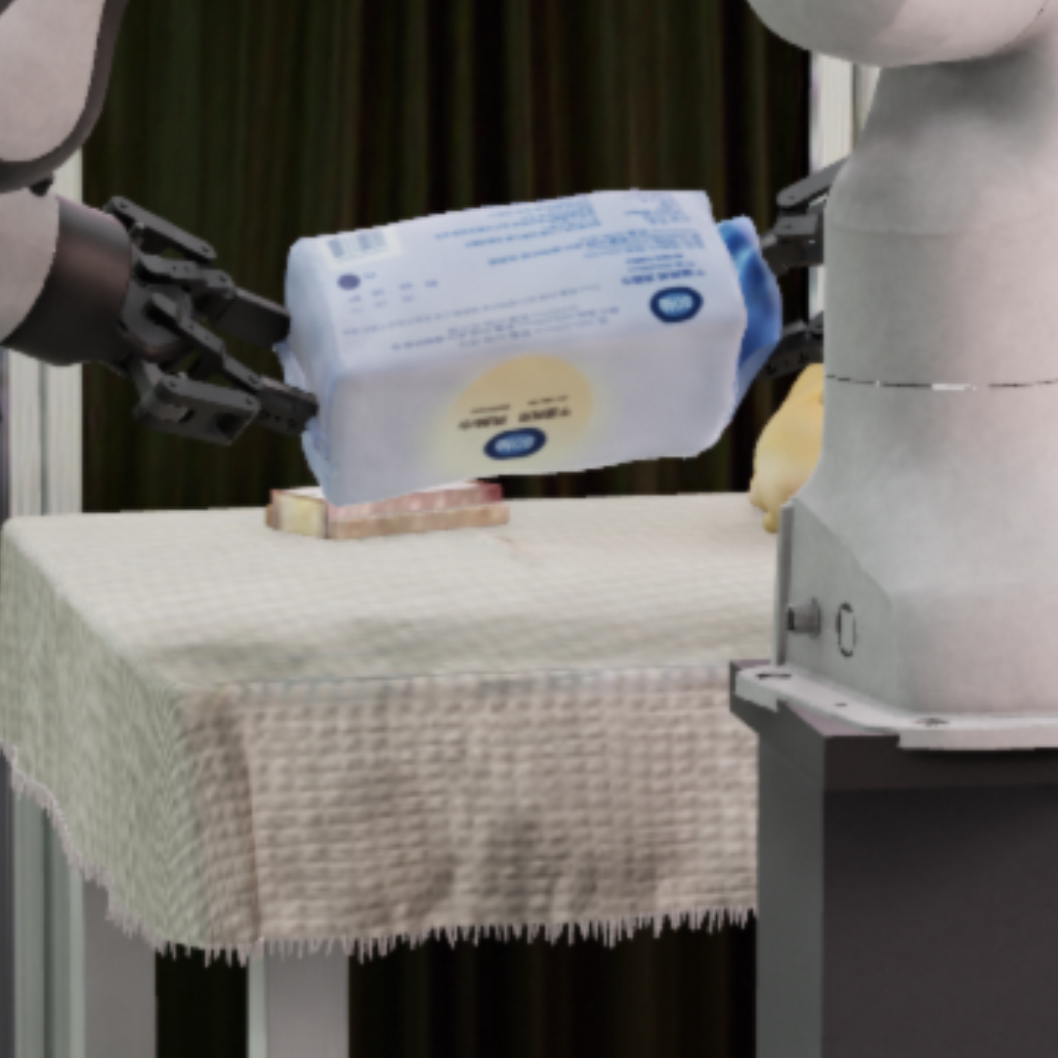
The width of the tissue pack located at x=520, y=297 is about 0.13 m.
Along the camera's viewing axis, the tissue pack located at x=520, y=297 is 2.96 m out.
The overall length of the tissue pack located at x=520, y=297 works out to 0.24 m.
